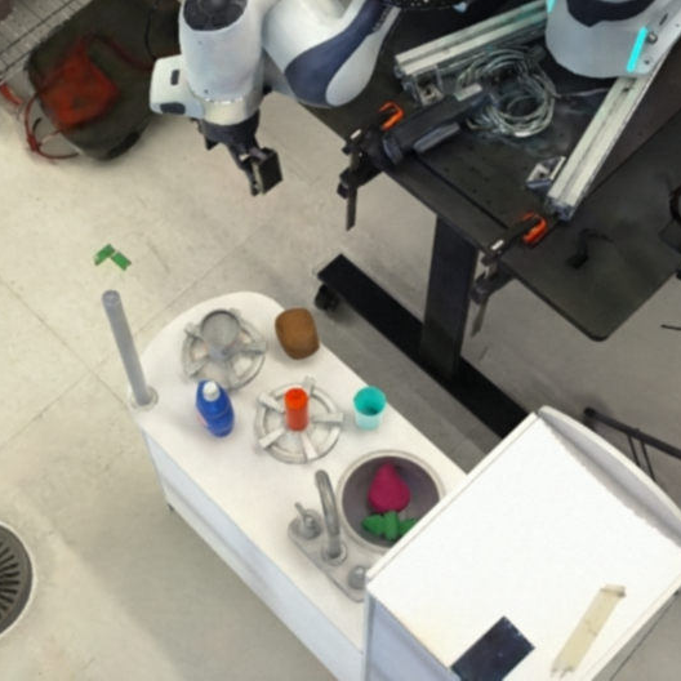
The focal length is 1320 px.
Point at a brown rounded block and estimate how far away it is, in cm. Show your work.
Pixel: (288, 323)
Endpoints: (287, 309), (306, 357)
Span in the image = sqrt((306 - 287)^2 + (357 - 309)^2) = 52 px
Real span: about 8.0 cm
Depth = focal length * real span / span in the image = 1320 * 8.0 / 52 = 203.1 cm
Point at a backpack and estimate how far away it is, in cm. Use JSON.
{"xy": [99, 103], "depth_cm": 274.9}
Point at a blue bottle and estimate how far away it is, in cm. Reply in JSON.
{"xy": [207, 410], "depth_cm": 196.9}
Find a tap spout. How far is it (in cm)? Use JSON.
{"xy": [333, 538], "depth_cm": 183.5}
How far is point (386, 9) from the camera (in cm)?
136.7
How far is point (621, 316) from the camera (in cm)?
173.5
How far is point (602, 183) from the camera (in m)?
1.829
